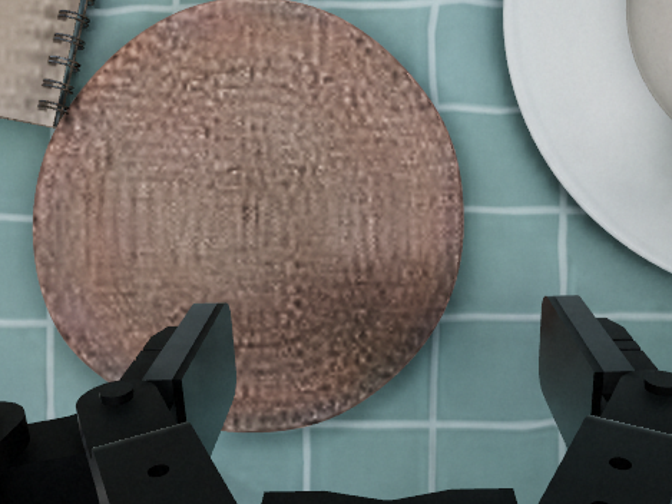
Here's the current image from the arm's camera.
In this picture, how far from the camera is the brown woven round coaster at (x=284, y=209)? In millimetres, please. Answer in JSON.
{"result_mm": 261}
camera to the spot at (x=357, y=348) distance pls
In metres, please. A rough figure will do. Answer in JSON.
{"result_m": 0.26}
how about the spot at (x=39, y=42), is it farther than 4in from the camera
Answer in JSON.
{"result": true}
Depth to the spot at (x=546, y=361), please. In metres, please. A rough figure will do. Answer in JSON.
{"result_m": 0.15}
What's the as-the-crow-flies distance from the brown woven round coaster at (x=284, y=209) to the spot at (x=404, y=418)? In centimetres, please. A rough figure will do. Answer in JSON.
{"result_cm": 9}
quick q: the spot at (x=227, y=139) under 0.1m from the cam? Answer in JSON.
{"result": false}
